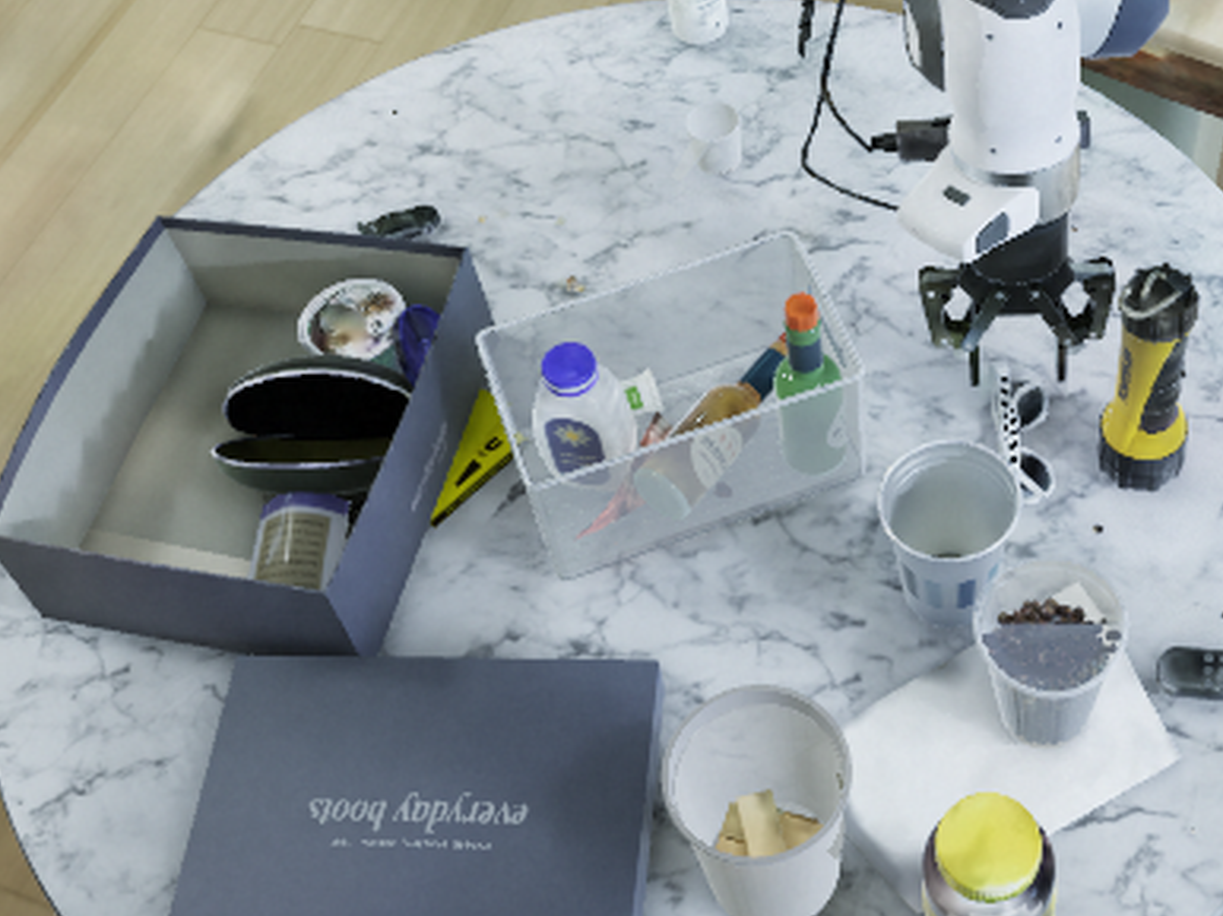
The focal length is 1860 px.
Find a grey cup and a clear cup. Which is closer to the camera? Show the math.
Grey cup: pixel (971, 518), depth ≈ 132.6 cm
Clear cup: pixel (1021, 664), depth ≈ 116.5 cm
Depths: 116.5 < 132.6
Answer: clear cup
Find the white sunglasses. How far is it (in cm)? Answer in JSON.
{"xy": [1024, 394], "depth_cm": 143.5}
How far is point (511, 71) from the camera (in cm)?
171.7
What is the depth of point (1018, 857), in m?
1.054
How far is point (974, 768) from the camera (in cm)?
125.5
